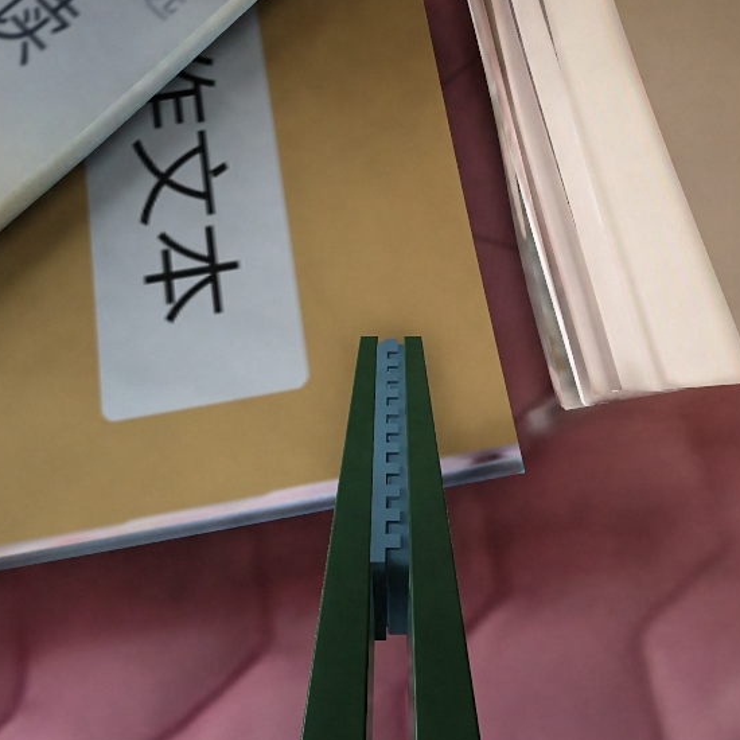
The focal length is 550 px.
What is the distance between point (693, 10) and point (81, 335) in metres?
0.150

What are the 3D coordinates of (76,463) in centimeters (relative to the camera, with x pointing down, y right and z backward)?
(2.2, -7.2, -14.0)

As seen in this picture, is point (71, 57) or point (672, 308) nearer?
point (672, 308)

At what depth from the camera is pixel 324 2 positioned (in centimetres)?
15.2

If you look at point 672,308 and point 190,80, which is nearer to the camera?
point 672,308

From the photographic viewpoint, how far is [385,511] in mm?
80

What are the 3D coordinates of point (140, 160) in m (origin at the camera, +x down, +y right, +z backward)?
(-0.058, -0.063, -0.149)

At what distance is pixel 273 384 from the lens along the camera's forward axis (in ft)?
0.458

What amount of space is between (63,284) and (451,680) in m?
0.134

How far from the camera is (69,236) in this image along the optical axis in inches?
5.82

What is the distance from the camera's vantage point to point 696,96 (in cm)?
8.4

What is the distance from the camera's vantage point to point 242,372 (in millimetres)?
141

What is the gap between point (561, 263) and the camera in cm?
13.4

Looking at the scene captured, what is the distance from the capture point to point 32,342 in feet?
0.475

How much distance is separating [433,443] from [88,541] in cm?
9.6

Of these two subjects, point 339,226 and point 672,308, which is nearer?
point 672,308

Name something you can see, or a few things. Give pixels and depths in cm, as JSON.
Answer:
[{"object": "beige book", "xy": [603, 288], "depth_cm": 11.6}]

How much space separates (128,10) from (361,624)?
0.526 ft
